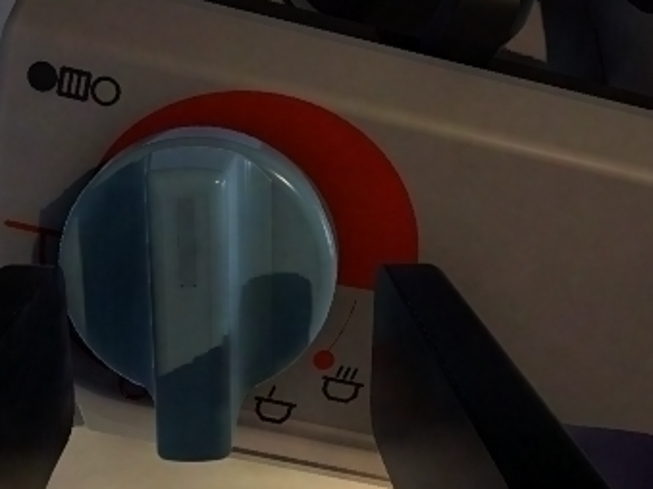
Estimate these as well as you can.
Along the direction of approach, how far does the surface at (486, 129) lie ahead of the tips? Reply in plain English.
Still 2.4 centimetres.

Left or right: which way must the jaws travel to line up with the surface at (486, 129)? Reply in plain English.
Easy: right.

